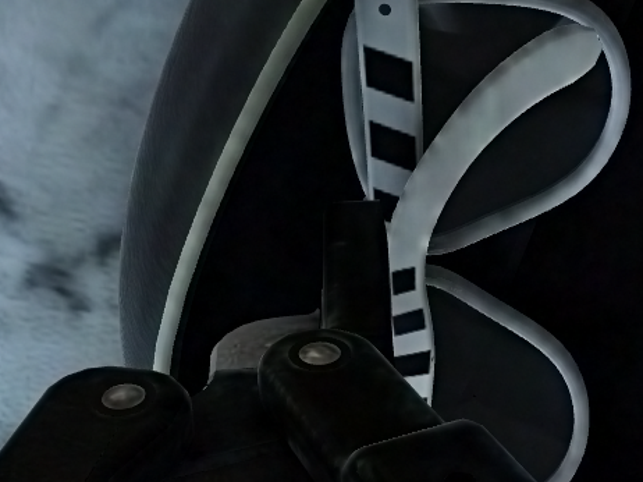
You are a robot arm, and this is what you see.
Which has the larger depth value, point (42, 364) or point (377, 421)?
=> Point (42, 364), I'd say.
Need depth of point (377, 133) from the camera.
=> 19.5 cm.
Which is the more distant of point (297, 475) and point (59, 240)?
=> My answer is point (59, 240).
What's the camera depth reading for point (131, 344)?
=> 18.3 cm.
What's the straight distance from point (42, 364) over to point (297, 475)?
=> Around 15.4 cm.
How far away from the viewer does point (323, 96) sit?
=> It's about 20.7 cm away.
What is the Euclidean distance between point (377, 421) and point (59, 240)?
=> Best guess: 14.3 cm.
